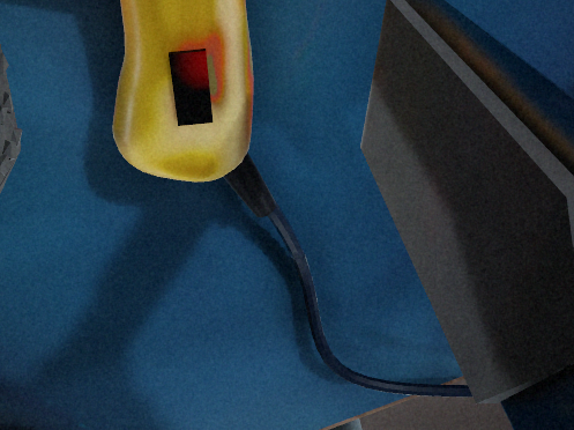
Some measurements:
From the jaws, how far left or right is the dark cord? Measure in meters. No need to be exact. Right: 0.05 metres
Looking at the image, is the spot at pixel 345,420 situated on the gripper's left or right? Right
I need to know whether the yellow glue gun near 177,75 is less than 0.013 metres from the hand's fingertips. True or false? False
The spot at pixel 255,186 is on the left or the right of the end effector? Right
